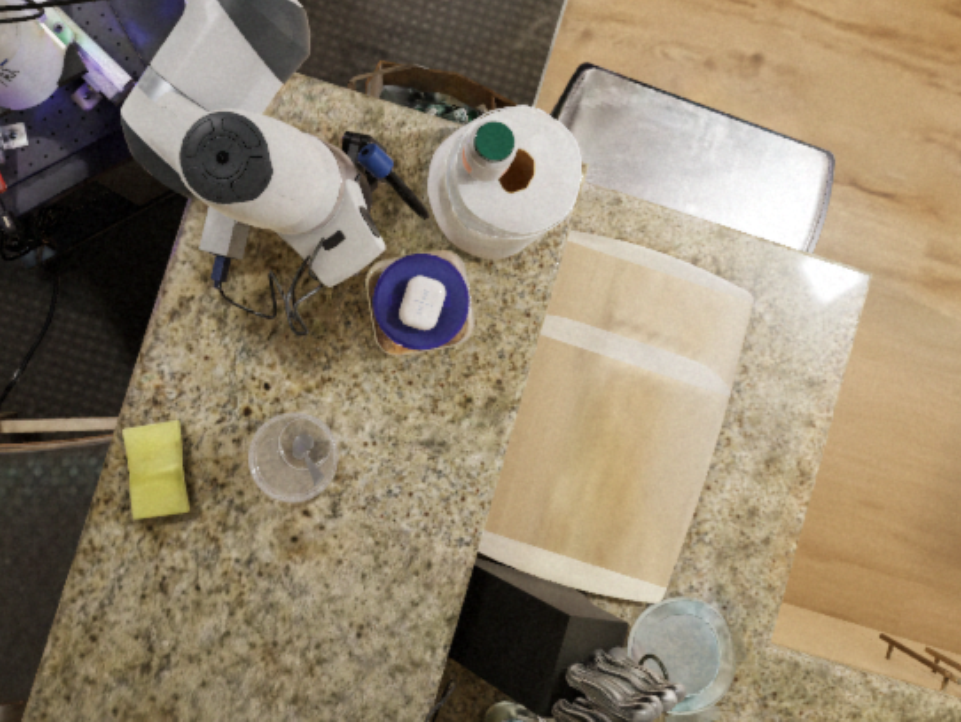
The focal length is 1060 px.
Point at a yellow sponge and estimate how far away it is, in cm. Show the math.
Position in the image: (156, 469)
Opposite edges: (150, 424), (161, 515)
Apparent size = √((161 - 150)² + (515 - 424)²) = 92 px
Physical size ≈ 11.7 cm
Depth = focal length × physical size / apparent size = 1060 × 11.7 / 92 = 134.8 cm
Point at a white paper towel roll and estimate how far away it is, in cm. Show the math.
Position in the image: (525, 192)
Opposite edges: (468, 124), (542, 235)
Apparent size = √((542 - 468)² + (235 - 124)²) = 133 px
Physical size ≈ 14.4 cm
Depth = focal length × physical size / apparent size = 1060 × 14.4 / 133 = 114.8 cm
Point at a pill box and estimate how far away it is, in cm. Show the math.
Position in the image: (419, 311)
Opposite edges: (414, 327), (430, 278)
Apparent size = √((430 - 414)² + (327 - 278)²) = 52 px
Physical size ≈ 6.0 cm
Depth = focal length × physical size / apparent size = 1060 × 6.0 / 52 = 122.3 cm
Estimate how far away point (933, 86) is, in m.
2.484
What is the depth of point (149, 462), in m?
1.352
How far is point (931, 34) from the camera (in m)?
2.490
